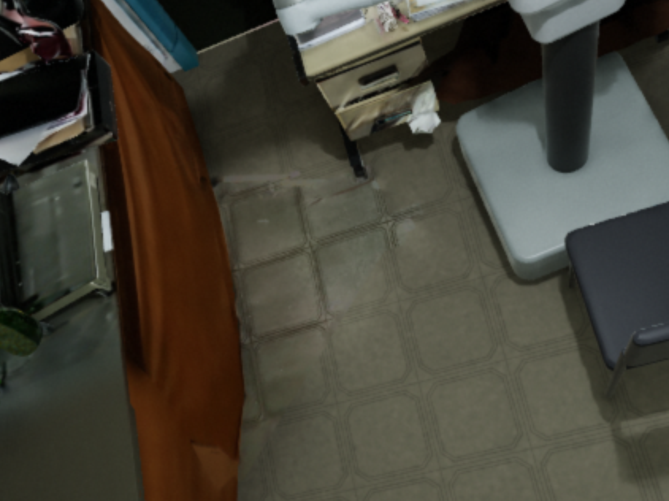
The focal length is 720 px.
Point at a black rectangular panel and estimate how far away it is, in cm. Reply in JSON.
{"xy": [48, 102], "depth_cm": 223.5}
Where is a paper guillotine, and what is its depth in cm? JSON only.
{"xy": [46, 259], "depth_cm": 212.8}
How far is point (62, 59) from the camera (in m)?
2.28
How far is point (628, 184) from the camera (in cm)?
223.1
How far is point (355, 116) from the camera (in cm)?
237.5
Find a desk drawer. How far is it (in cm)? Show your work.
Position in the image: (378, 67)
Edges: (323, 95), (424, 54)
Span in pixels = √((424 − 323)² + (95 − 54)²) = 109 px
Real span ≈ 32.9 cm
Depth = focal length × real span / span in pixels = 720 × 32.9 / 109 = 217.3 cm
